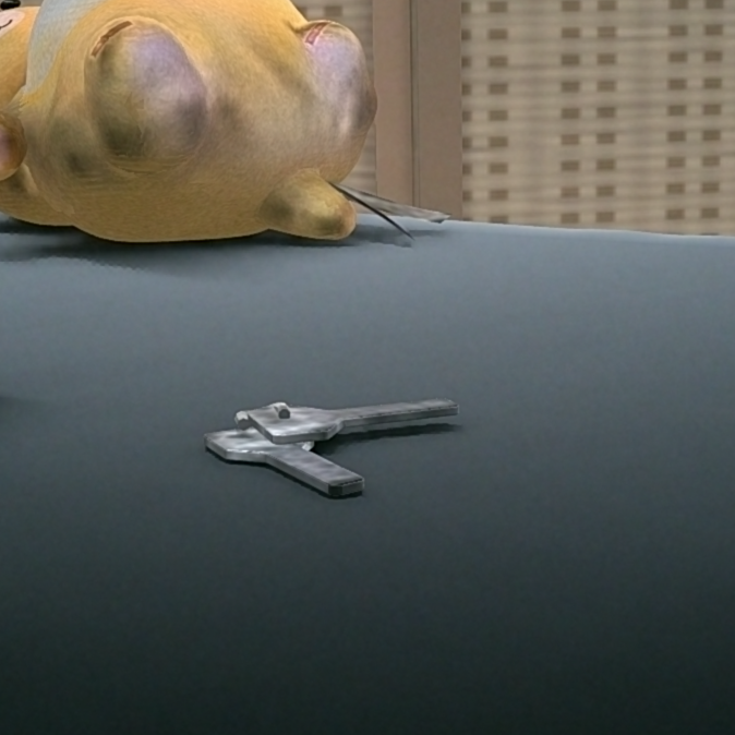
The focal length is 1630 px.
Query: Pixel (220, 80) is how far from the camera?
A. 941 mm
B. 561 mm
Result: B
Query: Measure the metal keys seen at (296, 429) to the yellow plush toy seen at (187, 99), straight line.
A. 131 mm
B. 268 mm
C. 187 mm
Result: B
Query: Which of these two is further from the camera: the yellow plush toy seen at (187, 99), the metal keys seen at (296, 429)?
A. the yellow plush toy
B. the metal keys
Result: A
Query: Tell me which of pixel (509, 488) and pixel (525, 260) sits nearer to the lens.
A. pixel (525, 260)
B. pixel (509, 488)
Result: B
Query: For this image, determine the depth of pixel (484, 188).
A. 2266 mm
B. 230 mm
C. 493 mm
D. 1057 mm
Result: D
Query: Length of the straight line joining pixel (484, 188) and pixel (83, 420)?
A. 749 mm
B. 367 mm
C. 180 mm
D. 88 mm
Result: A
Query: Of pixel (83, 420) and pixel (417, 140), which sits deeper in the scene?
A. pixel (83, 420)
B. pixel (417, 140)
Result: B
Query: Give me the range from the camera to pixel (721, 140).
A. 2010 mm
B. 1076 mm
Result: B
